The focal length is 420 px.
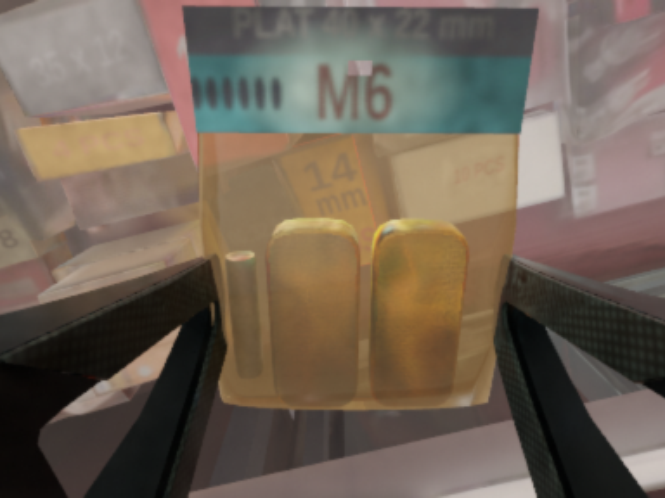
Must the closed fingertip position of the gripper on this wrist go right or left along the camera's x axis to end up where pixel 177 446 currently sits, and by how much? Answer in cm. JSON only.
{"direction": "left", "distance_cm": 3.5}

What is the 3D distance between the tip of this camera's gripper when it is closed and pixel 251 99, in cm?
4.6

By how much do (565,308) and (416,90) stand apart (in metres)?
0.05

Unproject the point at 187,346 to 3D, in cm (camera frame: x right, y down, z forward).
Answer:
(-3.0, 2.0, 8.8)

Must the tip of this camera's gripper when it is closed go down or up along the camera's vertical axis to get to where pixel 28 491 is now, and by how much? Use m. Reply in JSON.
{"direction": "down", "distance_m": 0.018}

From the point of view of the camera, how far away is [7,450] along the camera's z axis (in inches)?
1.61

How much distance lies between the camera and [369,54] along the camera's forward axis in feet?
0.28

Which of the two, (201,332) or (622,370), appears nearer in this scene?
(622,370)

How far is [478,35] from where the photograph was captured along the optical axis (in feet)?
0.27

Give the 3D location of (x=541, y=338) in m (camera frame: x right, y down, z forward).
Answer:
(0.044, 0.019, 0.087)

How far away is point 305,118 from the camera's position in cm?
8.9

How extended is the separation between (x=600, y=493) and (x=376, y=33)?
92 mm

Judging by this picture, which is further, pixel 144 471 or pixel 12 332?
pixel 144 471

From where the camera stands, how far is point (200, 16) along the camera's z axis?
83 mm

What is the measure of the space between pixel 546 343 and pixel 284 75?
0.08 meters

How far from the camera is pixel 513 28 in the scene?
0.269 feet

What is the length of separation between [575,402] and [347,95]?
2.98 inches

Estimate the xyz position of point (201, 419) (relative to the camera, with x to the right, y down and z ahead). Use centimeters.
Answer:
(-2.6, 3.4, 8.3)

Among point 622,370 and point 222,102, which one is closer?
point 622,370

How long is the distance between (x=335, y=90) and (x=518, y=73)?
0.125 feet

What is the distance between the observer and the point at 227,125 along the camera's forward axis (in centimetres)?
9.0

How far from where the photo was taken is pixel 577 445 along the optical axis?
0.240 ft

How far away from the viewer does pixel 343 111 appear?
8.8 centimetres

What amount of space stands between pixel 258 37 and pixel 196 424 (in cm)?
7.7

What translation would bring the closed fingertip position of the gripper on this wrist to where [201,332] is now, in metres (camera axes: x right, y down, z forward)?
(-0.034, 0.011, -0.009)
